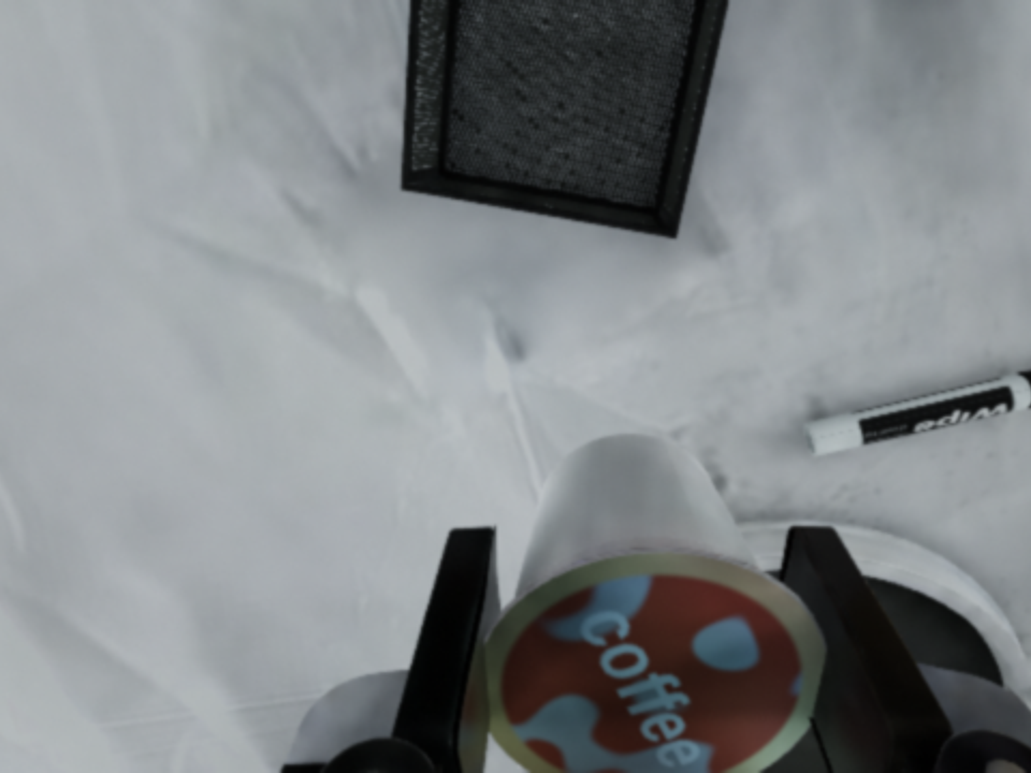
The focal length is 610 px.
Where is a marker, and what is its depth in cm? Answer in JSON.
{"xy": [956, 398], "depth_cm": 28.7}
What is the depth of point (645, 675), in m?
0.09
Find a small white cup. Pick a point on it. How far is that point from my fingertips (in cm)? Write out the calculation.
Where the fingertips would meet: pixel (639, 560), depth ~ 10.5 cm
Small white cup: pixel (675, 638), depth ~ 8.4 cm
Ahead = object depth - fingertip depth = 8.4 - 10.5 = -2.1 cm
Right of the fingertips ~ 0.3 cm
Down from the fingertips ~ 0.5 cm
Total distance = sqrt(ahead**2 + right**2 + down**2) = sqrt((-2.1)**2 + 0.3**2 + 0.5**2) = 2.2 cm
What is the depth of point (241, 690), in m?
0.39
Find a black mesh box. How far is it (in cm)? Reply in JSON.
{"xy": [673, 153], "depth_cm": 25.7}
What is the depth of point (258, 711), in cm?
39.9
